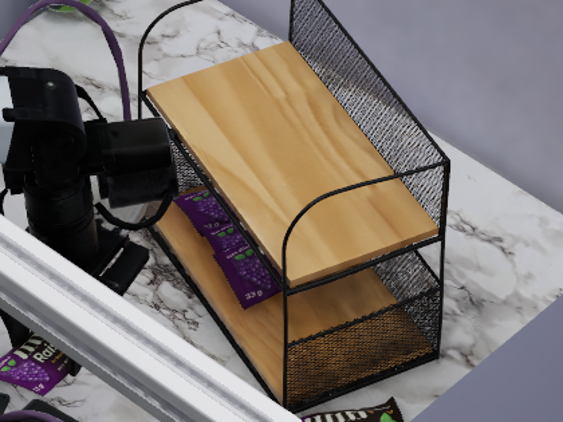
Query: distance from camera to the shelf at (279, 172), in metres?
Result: 2.87m
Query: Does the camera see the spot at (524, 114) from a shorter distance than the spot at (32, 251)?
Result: no
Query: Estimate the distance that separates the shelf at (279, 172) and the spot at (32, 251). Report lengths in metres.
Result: 1.25m
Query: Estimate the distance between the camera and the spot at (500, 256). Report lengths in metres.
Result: 3.04m
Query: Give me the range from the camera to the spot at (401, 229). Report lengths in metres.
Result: 2.82m
